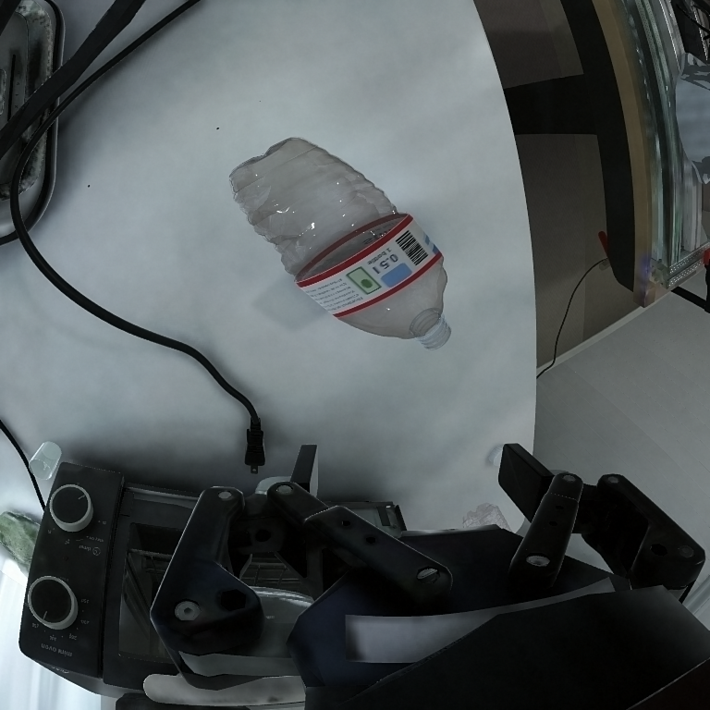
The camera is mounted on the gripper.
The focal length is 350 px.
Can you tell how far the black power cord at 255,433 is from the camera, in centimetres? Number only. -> 28.0
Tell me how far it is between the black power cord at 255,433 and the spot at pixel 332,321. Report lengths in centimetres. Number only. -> 11.3
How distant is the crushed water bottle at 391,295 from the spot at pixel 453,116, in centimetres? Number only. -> 14.3
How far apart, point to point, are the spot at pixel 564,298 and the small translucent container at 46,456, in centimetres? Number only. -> 161.2
